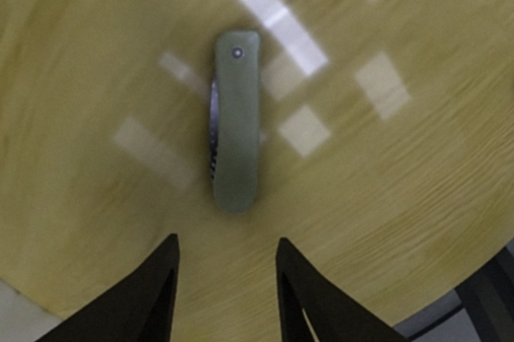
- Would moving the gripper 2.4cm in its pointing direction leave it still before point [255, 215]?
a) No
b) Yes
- b
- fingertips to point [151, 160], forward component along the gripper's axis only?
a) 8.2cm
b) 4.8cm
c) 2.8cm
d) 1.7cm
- b
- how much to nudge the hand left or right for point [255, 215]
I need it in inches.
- Right 0.6in
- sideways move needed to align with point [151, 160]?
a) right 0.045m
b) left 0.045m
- b
